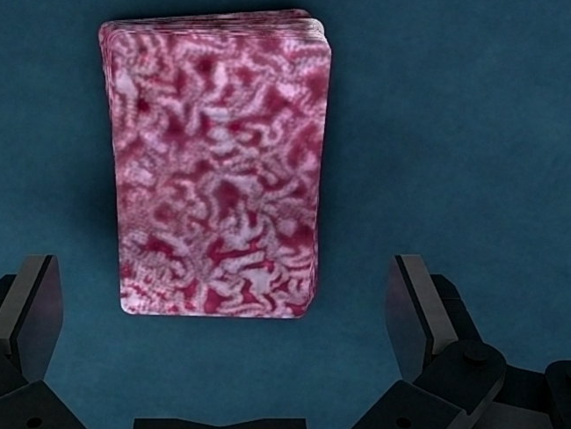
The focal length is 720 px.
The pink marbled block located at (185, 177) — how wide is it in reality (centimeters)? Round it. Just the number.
6

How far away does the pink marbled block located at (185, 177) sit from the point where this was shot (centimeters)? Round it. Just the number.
20

